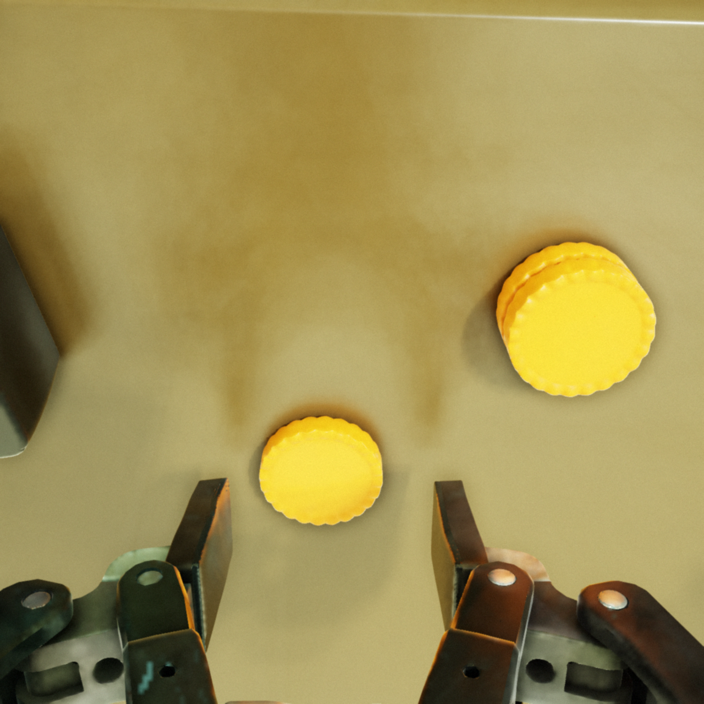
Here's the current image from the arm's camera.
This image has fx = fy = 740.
From the camera, how far is the scalloped disc at pixel x=337, y=481?
A) 7.6 inches
B) 4.7 inches
Answer: A
How far away does the point at x=604, y=337 sit from the point where this was shot?
A) 6.4 inches
B) 0.7 inches
C) 3.0 inches
D) 1.4 inches
Answer: A
In this picture, how far from the camera is the point at x=505, y=668?
A) 9.2 inches
B) 1.9 inches
C) 20.1 inches
D) 4.2 inches
Answer: D
Could you estimate how far the point at x=39, y=604 is from the camera?
A) 3.4 inches
B) 5.1 inches
Answer: B
depth of the point at x=603, y=280
A) 2.8 inches
B) 6.1 inches
Answer: B
How far would I have to move to get from the scalloped disc at pixel x=337, y=481 to the point at x=505, y=668 in a straight line?
A) 3.5 inches
B) 5.7 inches
C) 14.6 inches
D) 9.1 inches
Answer: A
What depth would a depth sensor at the camera report for the point at x=157, y=539?
A) 5.5 inches
B) 19.6 inches
C) 12.8 inches
D) 8.4 inches
Answer: D
